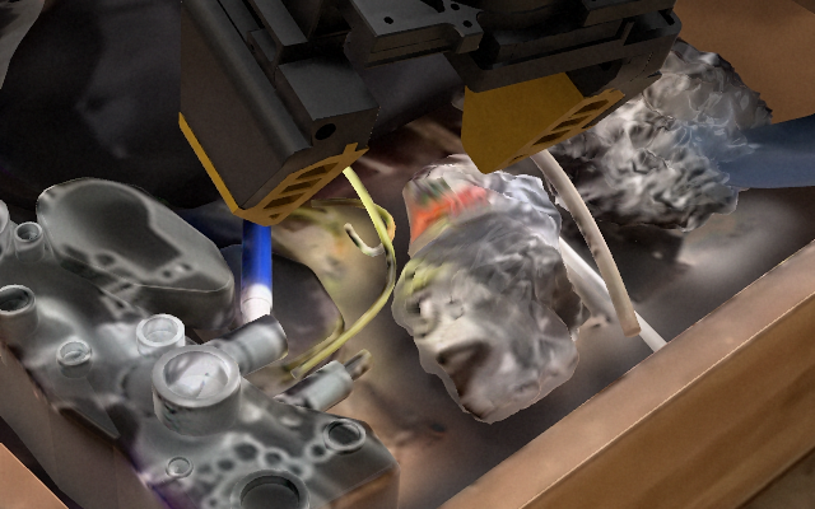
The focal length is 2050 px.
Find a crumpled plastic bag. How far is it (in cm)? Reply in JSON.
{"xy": [487, 299], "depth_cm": 71.1}
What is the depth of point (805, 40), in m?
0.807
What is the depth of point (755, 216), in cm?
81.0
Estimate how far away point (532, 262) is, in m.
0.721
